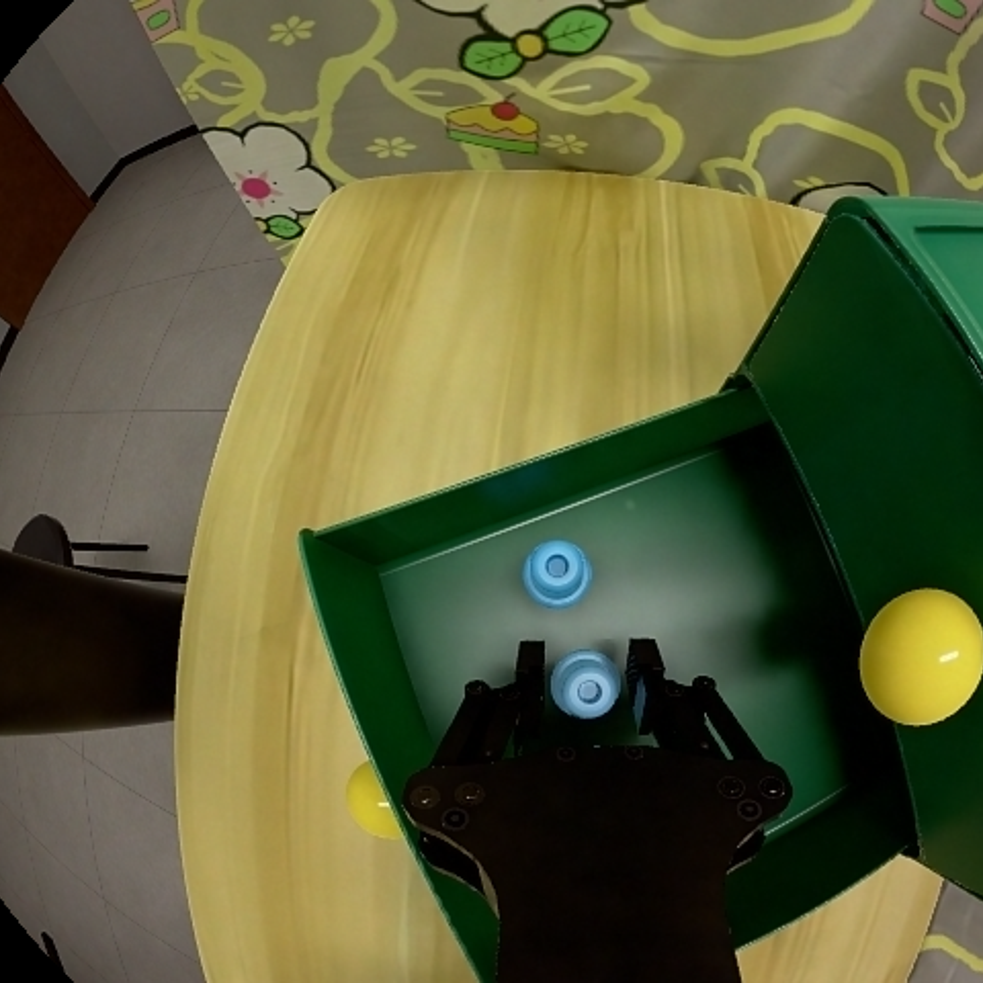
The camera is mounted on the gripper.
tool-frame move to the blue stepped cylinder @ <545, 570>: Left: 0.01 meters; up: 0.03 meters; forward: 0.01 meters
Cam-frame TCP up/down to face point <580, 345>: Up
point <469, 410> offset from gripper (L/R): Left: 0.07 meters
